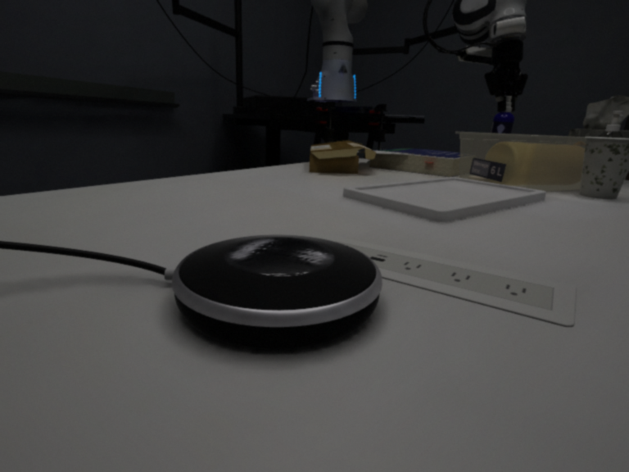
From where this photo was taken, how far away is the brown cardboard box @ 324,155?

845 millimetres.

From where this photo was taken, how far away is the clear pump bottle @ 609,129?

864 millimetres.

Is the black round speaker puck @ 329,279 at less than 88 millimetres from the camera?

Nope.

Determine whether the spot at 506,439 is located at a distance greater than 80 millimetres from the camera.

Yep.

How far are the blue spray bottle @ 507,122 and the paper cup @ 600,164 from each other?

352 millimetres.

